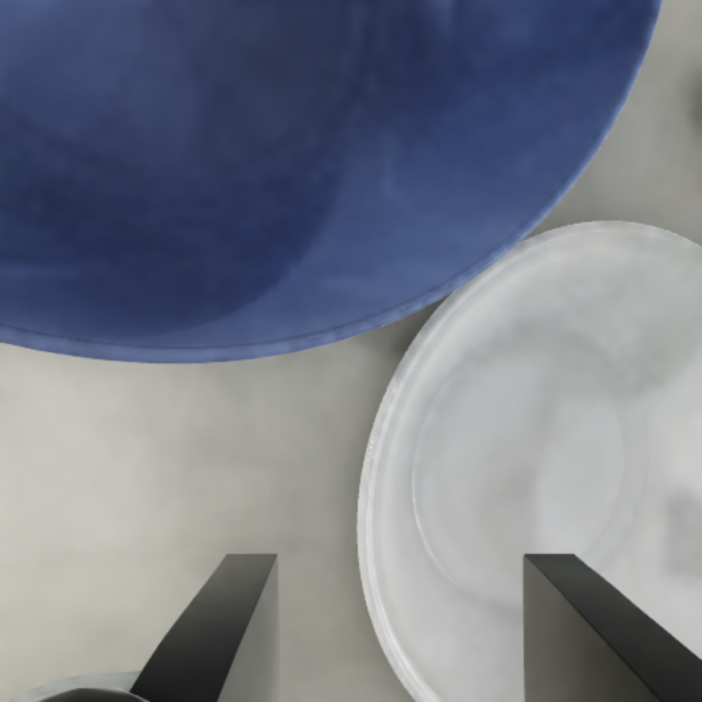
[INFO] the spot at <176, 488> z distance from camera (centimetres): 15.2
[INFO] Euclidean the spot at <520, 350>–the spot at <643, 136> (centimetres): 8.1
[INFO] estimated depth of the spot at <107, 505> (centimetres): 14.7
[INFO] camera-to-spot at <643, 136> distance (centimetres): 19.4
[INFO] the spot at <669, 237> depth estimate (centimetres): 15.6
[INFO] measured depth of the spot at <167, 229> (centimetres): 13.9
[INFO] closest between the spot at <520, 350> and the spot at <103, 545>: spot at <103, 545>
